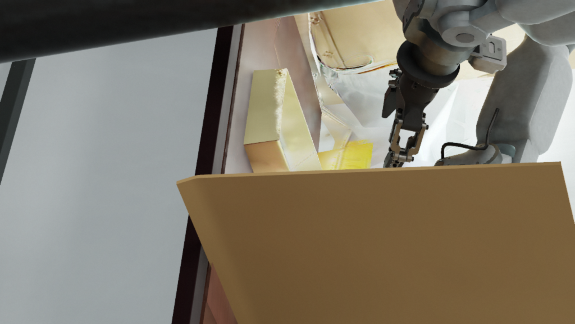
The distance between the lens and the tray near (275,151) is 281 centimetres.
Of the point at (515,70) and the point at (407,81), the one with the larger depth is the point at (515,70).
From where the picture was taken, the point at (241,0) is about 265 centimetres away.
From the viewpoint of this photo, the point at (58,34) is 271 centimetres away.
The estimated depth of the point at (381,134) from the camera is 330 centimetres.
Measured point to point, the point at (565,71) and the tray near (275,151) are 44 centimetres apart.
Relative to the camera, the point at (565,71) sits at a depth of 291 centimetres.
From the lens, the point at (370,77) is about 332 centimetres away.
